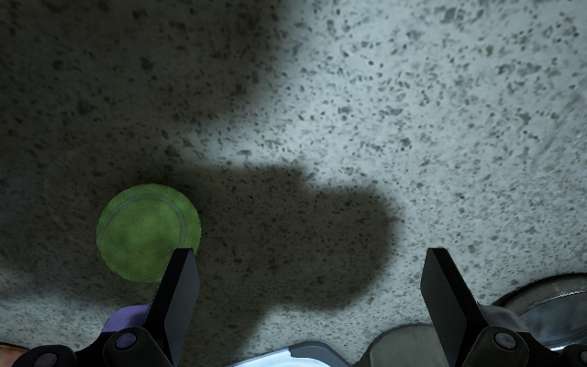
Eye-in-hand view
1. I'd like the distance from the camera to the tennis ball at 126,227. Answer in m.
0.228 m
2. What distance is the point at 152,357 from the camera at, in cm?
9.5 cm
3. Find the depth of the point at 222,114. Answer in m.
0.246 m
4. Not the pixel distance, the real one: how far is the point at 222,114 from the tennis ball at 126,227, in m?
0.091 m
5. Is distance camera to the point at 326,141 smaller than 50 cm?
yes
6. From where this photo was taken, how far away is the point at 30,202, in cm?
28.6 cm
